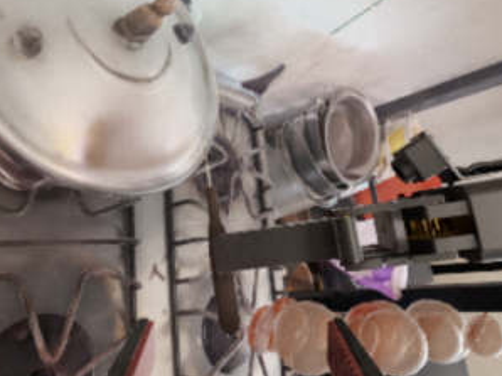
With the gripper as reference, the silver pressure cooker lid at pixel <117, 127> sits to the left.
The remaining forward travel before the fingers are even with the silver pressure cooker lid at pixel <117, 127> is 10 cm.
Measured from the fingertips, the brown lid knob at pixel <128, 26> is 22 cm away.
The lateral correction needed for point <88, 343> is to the left.
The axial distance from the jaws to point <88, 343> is 17 cm.
